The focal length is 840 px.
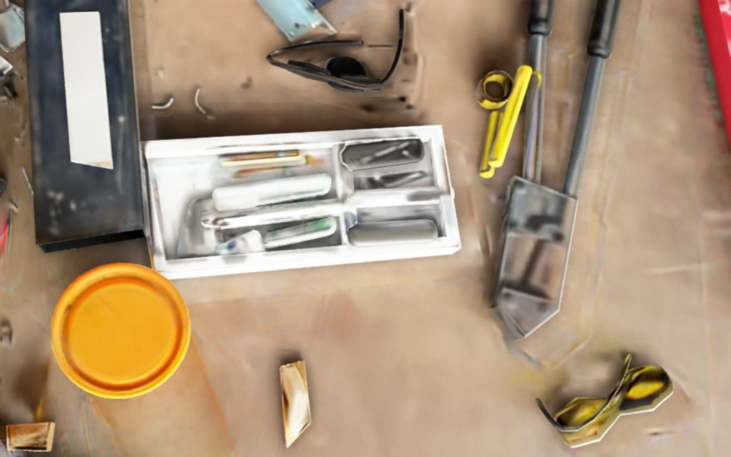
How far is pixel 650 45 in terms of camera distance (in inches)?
42.38

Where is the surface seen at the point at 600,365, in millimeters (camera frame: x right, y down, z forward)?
(269, 156, 966)

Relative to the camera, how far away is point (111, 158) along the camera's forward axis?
870 millimetres

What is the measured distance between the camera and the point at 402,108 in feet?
3.260

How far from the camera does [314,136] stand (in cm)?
92.9

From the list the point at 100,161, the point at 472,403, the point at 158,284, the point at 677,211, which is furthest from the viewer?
the point at 677,211

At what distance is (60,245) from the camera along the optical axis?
0.884 m

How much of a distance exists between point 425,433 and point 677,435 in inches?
11.66

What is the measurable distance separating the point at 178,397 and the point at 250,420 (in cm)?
7.9

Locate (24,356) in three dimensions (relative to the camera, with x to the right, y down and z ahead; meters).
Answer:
(-0.345, 0.130, 0.856)

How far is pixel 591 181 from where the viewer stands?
1.017m

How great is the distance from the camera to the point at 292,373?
888mm

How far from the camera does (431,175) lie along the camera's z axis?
0.961 m

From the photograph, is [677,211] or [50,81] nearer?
[50,81]

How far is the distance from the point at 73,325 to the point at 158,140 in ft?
0.805

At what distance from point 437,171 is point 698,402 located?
40.5 centimetres

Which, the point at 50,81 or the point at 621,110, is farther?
the point at 621,110
